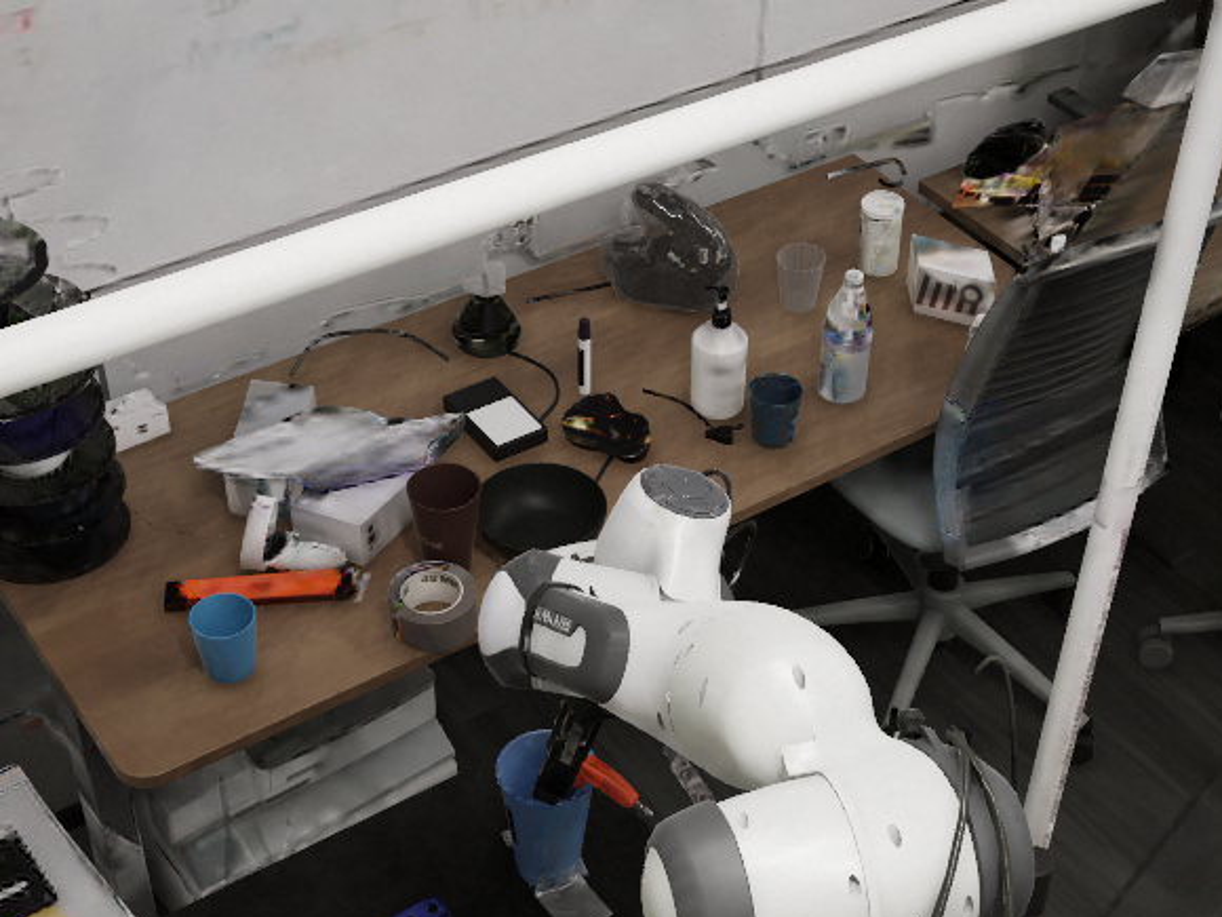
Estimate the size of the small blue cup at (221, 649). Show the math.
Real size: about 10.5 cm
Edges: (221, 592), (221, 682)
Size in pixels = 682 - 592 = 90 px
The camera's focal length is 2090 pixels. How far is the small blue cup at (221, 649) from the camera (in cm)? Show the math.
Depth = focal length * real size / size in pixels = 2090 * 10.5 / 90 = 243.8 cm
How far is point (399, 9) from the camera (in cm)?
274.8
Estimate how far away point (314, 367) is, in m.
2.915
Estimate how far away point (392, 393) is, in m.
2.877
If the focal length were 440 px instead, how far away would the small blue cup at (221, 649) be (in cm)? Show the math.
Depth = focal length * real size / size in pixels = 440 * 10.5 / 90 = 51.3 cm
